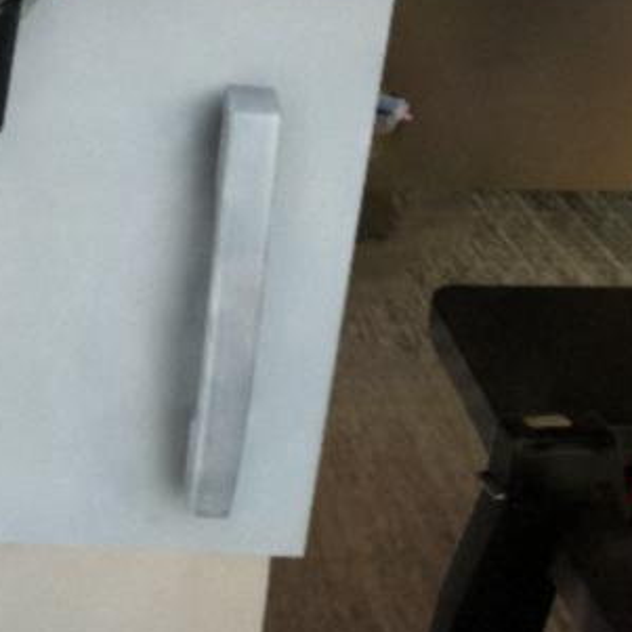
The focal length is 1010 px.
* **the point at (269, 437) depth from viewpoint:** 305 millimetres
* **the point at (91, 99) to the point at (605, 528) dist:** 297 millimetres
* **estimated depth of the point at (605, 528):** 443 millimetres
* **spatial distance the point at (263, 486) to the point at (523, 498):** 145 millimetres
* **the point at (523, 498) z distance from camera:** 421 millimetres
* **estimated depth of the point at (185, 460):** 306 millimetres
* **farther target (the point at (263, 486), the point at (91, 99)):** the point at (263, 486)
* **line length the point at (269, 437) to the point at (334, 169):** 87 millimetres
